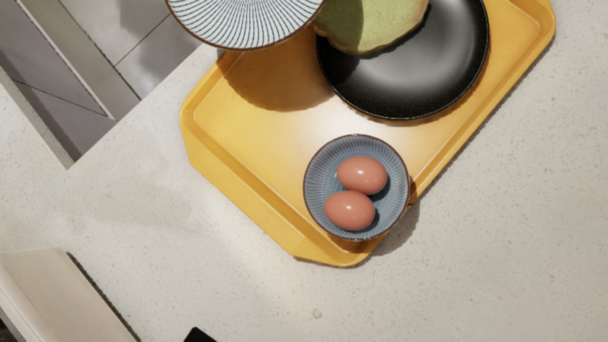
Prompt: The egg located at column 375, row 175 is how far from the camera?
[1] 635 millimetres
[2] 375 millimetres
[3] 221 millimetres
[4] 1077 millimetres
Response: 1

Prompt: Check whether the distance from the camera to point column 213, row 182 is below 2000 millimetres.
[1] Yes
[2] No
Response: 1

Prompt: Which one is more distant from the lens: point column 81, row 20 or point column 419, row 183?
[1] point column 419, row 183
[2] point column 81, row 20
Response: 2

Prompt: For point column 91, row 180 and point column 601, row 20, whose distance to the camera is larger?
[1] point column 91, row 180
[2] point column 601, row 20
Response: 1

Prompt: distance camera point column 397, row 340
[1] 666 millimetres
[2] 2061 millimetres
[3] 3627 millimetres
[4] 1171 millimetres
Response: 1

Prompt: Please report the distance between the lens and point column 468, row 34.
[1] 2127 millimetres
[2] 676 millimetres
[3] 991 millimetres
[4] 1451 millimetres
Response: 2

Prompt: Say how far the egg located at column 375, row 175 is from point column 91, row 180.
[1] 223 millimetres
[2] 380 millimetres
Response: 2

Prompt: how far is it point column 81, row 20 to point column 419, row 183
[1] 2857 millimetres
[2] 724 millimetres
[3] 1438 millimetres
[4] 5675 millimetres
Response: 3

